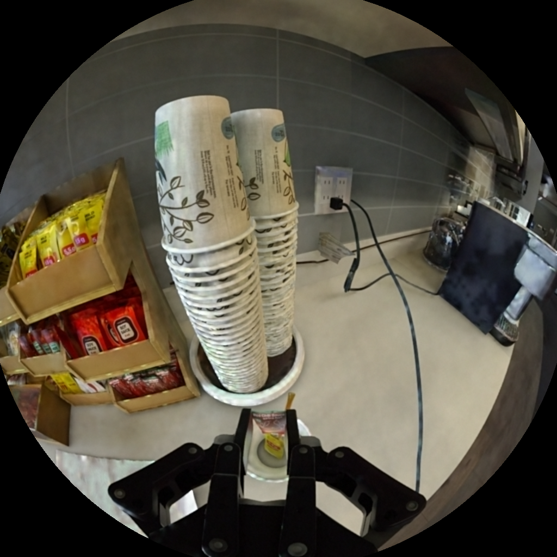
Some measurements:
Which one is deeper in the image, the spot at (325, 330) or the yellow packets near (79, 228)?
The spot at (325, 330), by depth.
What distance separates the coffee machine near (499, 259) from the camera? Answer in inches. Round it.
The depth is 12 in.
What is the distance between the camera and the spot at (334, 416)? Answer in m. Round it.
Close to 0.28 m.
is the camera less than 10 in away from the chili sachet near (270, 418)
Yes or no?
yes
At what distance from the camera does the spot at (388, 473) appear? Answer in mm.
It's about 176 mm away.
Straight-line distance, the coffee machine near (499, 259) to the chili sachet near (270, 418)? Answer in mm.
My estimate is 634 mm.
